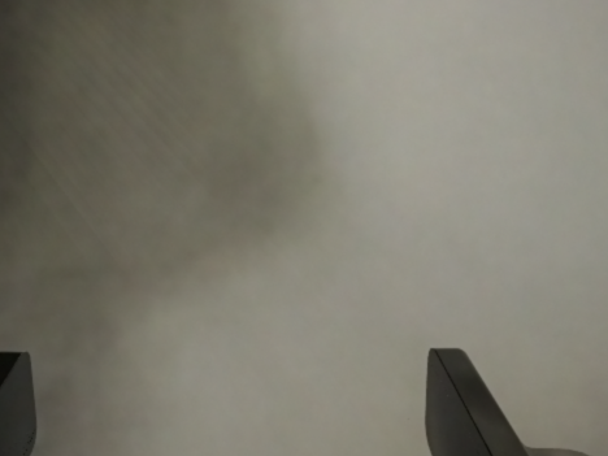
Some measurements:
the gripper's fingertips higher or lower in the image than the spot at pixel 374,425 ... higher
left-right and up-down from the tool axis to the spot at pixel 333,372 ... 0.034 m to the right, then 0.053 m down
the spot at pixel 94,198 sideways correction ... 0.049 m to the left
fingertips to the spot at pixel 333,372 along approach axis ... 0.082 m
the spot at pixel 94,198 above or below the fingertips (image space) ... above
